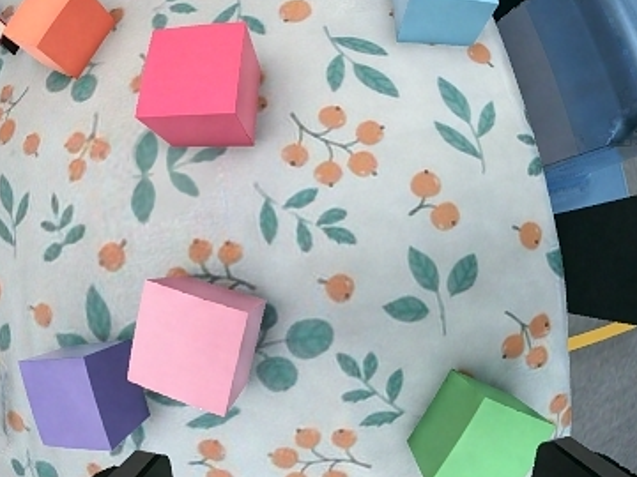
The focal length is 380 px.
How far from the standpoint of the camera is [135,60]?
298 mm

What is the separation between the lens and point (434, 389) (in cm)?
27.7

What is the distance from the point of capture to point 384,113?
0.953 feet

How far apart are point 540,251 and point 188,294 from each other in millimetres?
270

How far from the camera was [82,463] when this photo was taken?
0.905ft

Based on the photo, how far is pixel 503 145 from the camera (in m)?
0.286

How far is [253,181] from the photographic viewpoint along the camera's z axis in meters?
0.289

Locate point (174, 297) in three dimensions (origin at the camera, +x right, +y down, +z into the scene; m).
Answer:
(-0.086, 0.036, 0.215)

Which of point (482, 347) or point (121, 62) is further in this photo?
point (121, 62)

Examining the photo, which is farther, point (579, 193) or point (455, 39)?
point (579, 193)

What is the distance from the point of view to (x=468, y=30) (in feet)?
0.875

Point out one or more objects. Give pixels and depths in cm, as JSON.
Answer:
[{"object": "blue cube", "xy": [455, 9], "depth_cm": 24.0}, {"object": "orange cube", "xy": [43, 18], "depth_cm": 22.9}, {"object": "green cube", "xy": [473, 435], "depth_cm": 20.7}, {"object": "pink cube", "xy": [195, 318], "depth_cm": 21.4}, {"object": "purple cube", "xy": [75, 386], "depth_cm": 21.1}]

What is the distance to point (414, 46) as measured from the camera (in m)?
0.293

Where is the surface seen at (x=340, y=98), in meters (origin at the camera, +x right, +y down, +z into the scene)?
(0.018, -0.114, 0.292)

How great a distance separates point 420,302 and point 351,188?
0.338ft

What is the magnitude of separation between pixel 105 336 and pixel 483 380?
1.044 ft

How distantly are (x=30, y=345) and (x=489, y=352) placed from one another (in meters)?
0.412

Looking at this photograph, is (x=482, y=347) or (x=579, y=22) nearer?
(x=482, y=347)
